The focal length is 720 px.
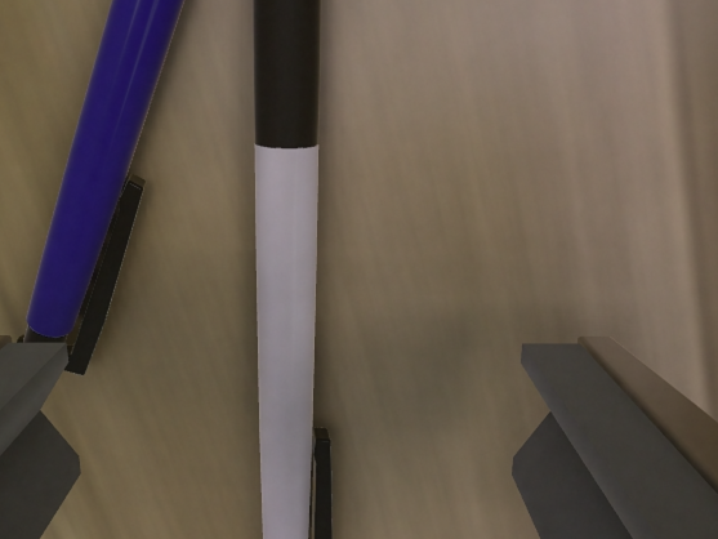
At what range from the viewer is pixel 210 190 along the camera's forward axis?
11.9 cm

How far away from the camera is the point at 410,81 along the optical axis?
0.110 m

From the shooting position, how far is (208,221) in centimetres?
12.0

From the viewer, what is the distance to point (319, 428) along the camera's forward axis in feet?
0.424

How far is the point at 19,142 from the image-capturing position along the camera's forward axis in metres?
0.120

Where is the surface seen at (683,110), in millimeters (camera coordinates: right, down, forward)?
(47, -23, 107)

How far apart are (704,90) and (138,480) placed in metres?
0.120

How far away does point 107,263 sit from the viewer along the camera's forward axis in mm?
119

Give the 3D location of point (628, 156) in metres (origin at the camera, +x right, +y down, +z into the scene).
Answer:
(0.041, -0.017, 0.110)

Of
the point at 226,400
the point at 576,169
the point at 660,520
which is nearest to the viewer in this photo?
the point at 660,520

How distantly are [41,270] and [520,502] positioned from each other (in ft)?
0.308

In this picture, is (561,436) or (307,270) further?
(307,270)

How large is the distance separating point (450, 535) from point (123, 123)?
3.71 inches

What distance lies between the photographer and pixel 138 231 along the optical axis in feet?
0.402

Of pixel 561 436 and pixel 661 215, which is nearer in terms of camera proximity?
pixel 561 436

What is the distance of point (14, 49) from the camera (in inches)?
4.51

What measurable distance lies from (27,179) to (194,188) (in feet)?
0.097
